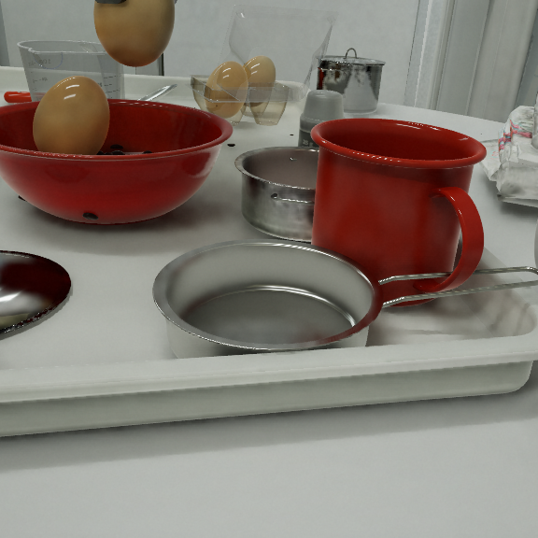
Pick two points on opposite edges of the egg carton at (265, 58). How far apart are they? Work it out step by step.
Physical size ≈ 9.4 cm
Edges: (225, 37), (309, 82)
Apparent size = √((309 - 225)² + (82 - 37)²) = 95 px
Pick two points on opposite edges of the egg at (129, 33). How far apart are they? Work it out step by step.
Physical size ≈ 4.2 cm
Edges: (97, 33), (171, 33)
Apparent size = 171 - 97 = 74 px
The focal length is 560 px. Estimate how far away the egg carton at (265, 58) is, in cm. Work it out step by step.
Depth = focal length · physical size / apparent size = 560 · 9.4 / 95 = 55.4 cm
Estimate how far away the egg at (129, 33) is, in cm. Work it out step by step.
Depth = focal length · physical size / apparent size = 560 · 4.2 / 74 = 31.8 cm
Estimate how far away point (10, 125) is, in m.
0.385
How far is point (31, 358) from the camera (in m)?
0.234
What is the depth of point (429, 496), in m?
0.193
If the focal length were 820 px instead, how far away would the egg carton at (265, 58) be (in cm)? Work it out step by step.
Depth = focal length · physical size / apparent size = 820 · 9.4 / 95 = 81.1 cm
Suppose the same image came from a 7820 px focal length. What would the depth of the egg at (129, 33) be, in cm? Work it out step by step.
Depth = focal length · physical size / apparent size = 7820 · 4.2 / 74 = 443.8 cm
